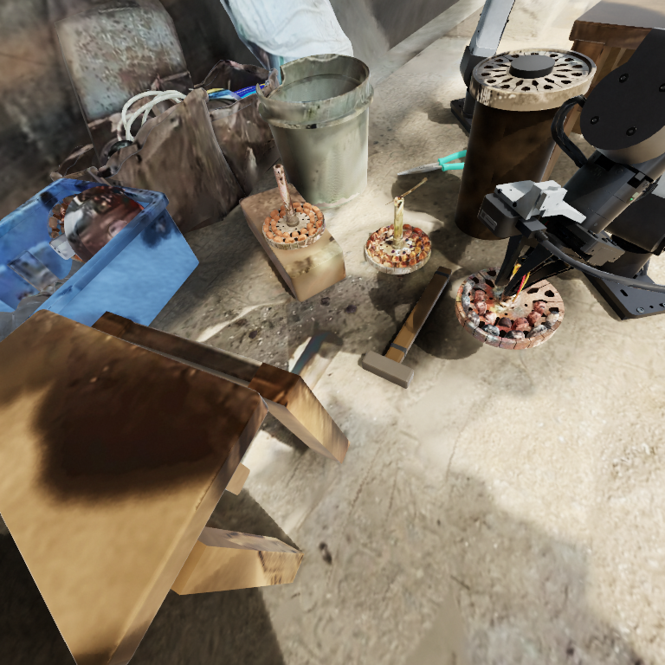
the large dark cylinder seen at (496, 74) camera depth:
0.518 m
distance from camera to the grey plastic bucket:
0.673 m
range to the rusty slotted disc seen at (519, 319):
0.415 m
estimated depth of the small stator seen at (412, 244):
0.690 m
